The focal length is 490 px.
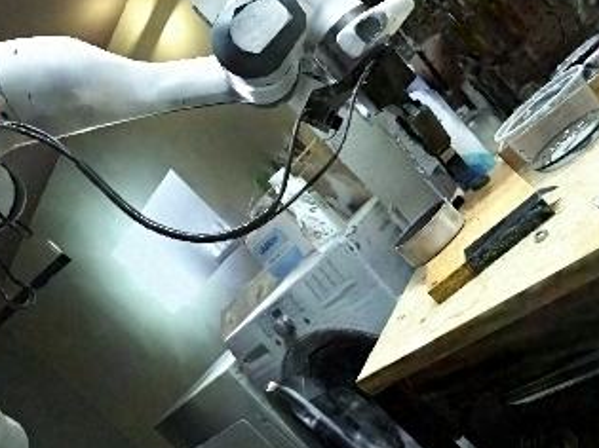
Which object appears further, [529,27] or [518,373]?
[529,27]

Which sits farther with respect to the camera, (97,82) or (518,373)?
(97,82)

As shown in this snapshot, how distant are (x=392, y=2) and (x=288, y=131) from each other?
1.67m

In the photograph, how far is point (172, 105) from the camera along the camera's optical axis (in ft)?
2.23

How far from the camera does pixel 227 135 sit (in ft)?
7.72

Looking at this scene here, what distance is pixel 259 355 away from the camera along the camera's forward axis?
1.51 metres

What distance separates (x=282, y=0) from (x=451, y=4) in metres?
0.42

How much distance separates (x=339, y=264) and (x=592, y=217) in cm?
86.7

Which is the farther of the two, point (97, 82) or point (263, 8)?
point (97, 82)

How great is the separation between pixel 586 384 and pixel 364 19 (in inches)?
18.95

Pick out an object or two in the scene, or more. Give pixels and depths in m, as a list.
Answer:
- clear plastic container (552, 114): 0.462 m
- washing machine door (379, 445): 1.151 m

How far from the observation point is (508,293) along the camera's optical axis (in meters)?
0.35

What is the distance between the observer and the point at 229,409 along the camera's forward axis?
5.913 ft

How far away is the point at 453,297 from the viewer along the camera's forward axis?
44.2 centimetres

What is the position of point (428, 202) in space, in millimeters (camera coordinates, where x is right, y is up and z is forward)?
(293, 48, 1054)

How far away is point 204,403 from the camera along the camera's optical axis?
6.139 feet

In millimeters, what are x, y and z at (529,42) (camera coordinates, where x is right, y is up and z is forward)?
(394, 309, 783)

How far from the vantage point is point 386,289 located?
1.15m
